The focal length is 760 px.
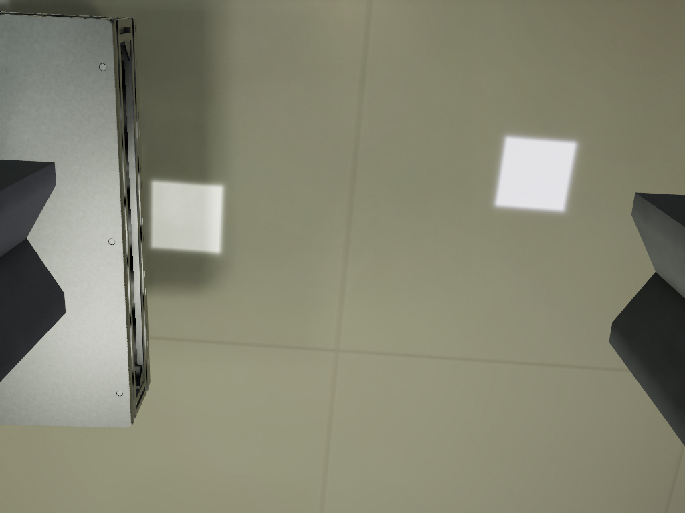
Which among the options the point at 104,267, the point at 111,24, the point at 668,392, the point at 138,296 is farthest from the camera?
the point at 138,296

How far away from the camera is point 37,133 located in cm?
103.1

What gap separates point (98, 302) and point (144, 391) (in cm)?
22.5

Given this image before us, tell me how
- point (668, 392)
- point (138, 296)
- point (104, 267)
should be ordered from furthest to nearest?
point (138, 296) > point (104, 267) > point (668, 392)

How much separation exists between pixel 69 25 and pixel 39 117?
13.1 cm

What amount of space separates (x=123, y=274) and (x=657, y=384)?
107.1 centimetres

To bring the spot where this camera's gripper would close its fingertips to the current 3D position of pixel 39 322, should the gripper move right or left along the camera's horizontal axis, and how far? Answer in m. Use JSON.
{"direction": "left", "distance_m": 0.038}

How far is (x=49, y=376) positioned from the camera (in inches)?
45.16

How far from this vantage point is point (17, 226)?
93mm

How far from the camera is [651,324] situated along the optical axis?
0.095 m

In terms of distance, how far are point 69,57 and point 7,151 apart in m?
0.159

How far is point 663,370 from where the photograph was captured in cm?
8.7

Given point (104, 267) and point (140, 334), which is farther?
point (140, 334)

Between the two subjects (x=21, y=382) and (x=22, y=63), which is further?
(x=21, y=382)

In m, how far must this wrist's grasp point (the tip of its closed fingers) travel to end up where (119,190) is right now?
1.000

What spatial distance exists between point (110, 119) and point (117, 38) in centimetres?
10.9

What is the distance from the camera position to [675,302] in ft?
0.304

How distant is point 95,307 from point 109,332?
4.4 cm

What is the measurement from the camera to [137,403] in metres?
1.236

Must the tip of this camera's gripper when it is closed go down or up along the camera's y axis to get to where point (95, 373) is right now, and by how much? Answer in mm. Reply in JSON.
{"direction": "down", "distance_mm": 180}

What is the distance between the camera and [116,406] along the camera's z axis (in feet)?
3.826

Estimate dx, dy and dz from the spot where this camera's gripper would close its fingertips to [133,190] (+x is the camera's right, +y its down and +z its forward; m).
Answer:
(-0.319, -0.097, 1.049)

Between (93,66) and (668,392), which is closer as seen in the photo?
(668,392)

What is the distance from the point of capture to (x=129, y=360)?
1151mm

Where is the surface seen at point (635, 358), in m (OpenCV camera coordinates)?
(0.036, 0.013, 0.094)

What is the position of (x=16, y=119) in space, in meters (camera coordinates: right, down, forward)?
(-0.439, -0.185, 1.024)

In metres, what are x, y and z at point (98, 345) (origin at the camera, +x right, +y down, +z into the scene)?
(-0.364, 0.132, 1.133)
